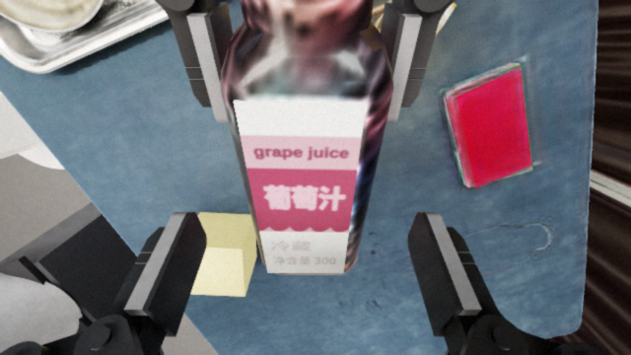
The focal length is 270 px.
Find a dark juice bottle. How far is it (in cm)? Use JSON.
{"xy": [312, 81], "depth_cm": 7.8}
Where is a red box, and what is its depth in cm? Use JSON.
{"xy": [497, 146], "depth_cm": 29.3}
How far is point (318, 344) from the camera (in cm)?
45.3
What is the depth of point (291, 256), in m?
0.140
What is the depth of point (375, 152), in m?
0.098
